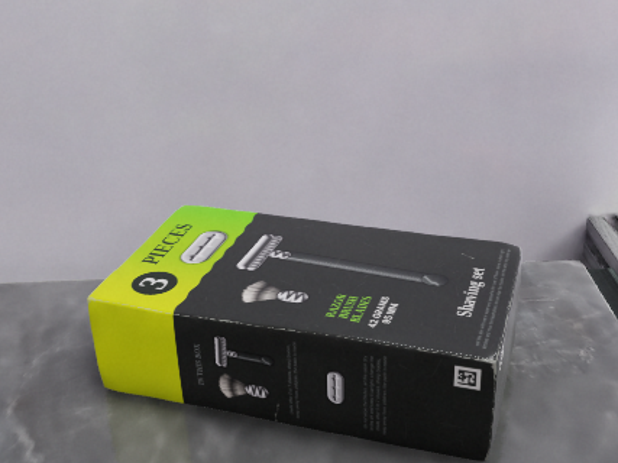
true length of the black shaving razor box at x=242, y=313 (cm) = 18.3
